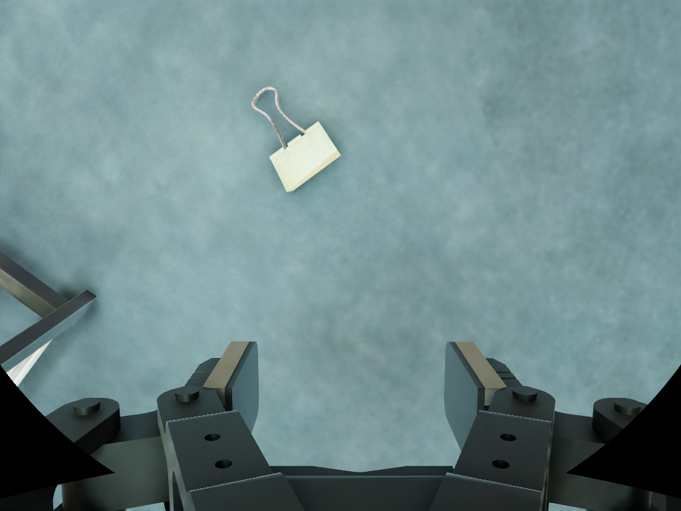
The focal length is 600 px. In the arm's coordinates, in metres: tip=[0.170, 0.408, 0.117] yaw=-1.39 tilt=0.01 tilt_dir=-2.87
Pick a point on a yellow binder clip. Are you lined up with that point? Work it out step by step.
Yellow binder clip: pixel (295, 160)
Where the gripper would land: (345, 261)
Offset right in the picture: about -0.027 m
Offset up in the picture: about 0.056 m
Picture right, in the arm's axes = (cos(yaw), sin(yaw)) = (cos(-1.39), sin(-1.39)) = (0.180, -0.984)
Picture up, in the arm's axes = (-sin(yaw), cos(yaw)) = (0.984, 0.180)
Move = offset right * picture right + offset up * picture up = -0.027 * (0.180, -0.984) + 0.056 * (0.984, 0.180) = (0.050, 0.037) m
Target = tip + move = (0.170, 0.408) + (0.050, 0.037) = (0.220, 0.445) m
Length of the move = sqrt(0.050^2 + 0.037^2) = 0.062 m
Lined up (within 0.02 m)? 0.062 >= 0.02, so no
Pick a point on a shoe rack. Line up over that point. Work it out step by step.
Shoe rack: pixel (11, 354)
Where the gripper would land: (345, 261)
Offset right in the picture: about -0.142 m
Offset up in the picture: about -0.024 m
Picture right, in the arm's axes = (cos(yaw), sin(yaw)) = (cos(-1.39), sin(-1.39)) = (0.180, -0.984)
Picture up, in the arm's axes = (-sin(yaw), cos(yaw)) = (0.984, 0.180)
Move = offset right * picture right + offset up * picture up = -0.142 * (0.180, -0.984) + (-0.024) * (0.984, 0.180) = (-0.049, 0.135) m
Target = tip + move = (0.170, 0.408) + (-0.049, 0.135) = (0.121, 0.543) m
Length of the move = sqrt((-0.049)^2 + 0.135^2) = 0.144 m
Lined up to begin with (within 0.02 m)? 0.144 >= 0.02, so no
